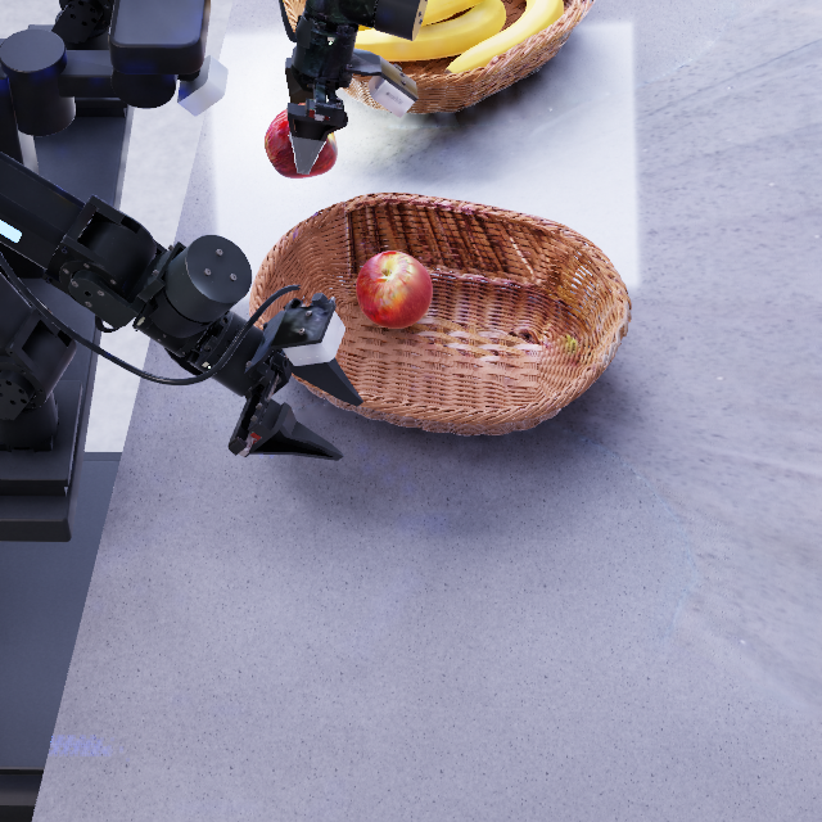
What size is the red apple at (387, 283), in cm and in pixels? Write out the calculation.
Actual span ~ 7.8 cm
Endpoints: (366, 262), (421, 317)
Span in pixels = sqrt((421 - 366)**2 + (317 - 262)**2) = 78 px
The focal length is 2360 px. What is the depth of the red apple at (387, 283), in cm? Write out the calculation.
Depth = focal length * actual span / span in pixels = 2360 * 7.8 / 78 = 236.0 cm
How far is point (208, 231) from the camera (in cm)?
248.5
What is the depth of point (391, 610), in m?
2.165
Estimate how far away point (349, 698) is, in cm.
210.3
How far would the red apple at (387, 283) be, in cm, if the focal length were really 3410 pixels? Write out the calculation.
Depth = focal length * actual span / span in pixels = 3410 * 7.8 / 78 = 341.0 cm
